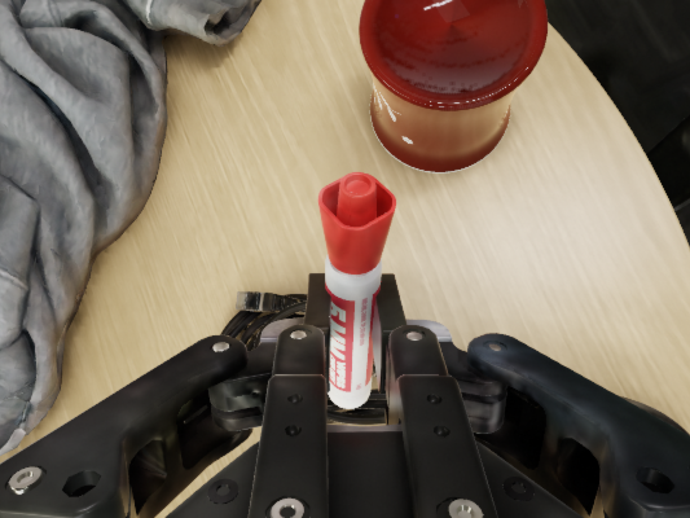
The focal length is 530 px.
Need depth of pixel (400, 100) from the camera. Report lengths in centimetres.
I'd say 26.7 centimetres.
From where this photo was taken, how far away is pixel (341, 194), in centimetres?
12.9 centimetres.
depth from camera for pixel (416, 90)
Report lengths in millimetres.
261 millimetres.
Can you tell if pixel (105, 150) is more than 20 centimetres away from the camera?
Yes.
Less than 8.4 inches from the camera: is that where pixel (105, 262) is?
No.
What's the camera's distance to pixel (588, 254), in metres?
Estimated at 0.328 metres.
